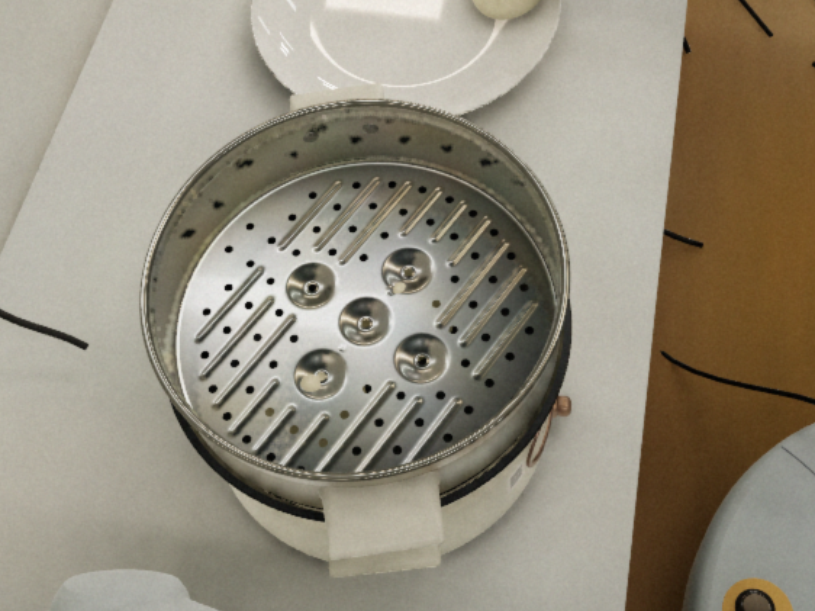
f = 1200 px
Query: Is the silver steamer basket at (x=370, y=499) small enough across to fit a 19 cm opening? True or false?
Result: False
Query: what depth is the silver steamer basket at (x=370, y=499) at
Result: 75.6 cm
